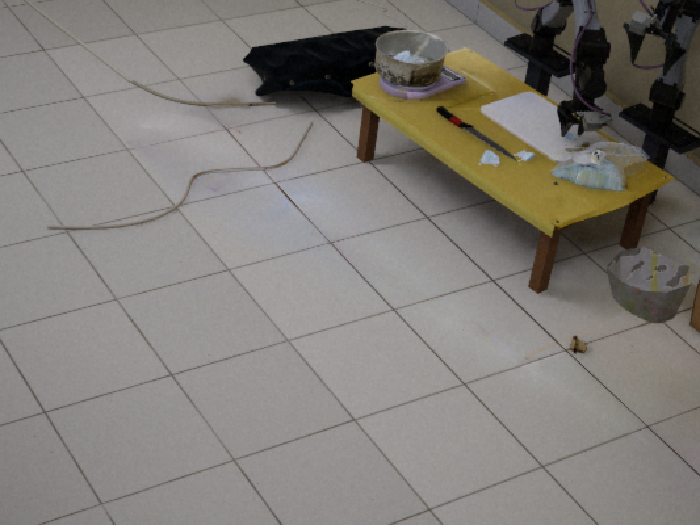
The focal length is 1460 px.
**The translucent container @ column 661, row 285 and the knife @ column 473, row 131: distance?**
0.63 metres

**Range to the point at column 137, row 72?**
4.38 metres

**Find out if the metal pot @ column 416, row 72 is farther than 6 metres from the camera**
no

